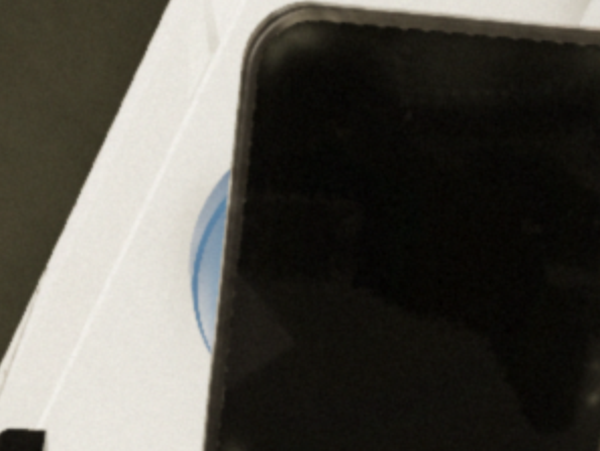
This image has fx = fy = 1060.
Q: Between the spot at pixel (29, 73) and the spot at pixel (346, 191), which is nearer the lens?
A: spot at pixel (346, 191)
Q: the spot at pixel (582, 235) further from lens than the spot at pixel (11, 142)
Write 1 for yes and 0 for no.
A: 0
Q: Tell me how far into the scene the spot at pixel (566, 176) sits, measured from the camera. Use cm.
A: 16.8
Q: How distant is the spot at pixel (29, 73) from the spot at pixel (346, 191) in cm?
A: 72.8
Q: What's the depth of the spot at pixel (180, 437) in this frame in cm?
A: 27.9
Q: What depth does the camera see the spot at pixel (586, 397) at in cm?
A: 18.0
